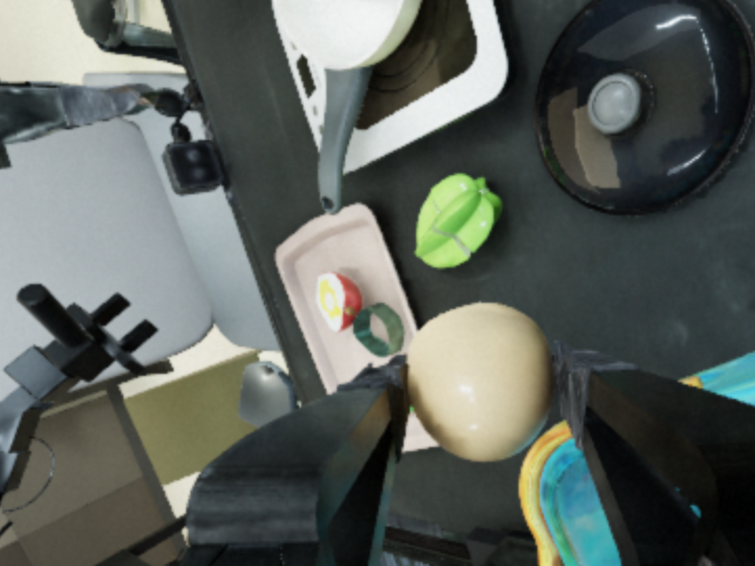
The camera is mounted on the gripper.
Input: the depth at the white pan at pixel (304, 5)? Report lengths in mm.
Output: 334
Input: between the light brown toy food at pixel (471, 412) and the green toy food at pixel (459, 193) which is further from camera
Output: green toy food
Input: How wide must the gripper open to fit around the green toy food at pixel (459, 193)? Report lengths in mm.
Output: 48
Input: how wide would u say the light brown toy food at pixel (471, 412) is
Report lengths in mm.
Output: 38
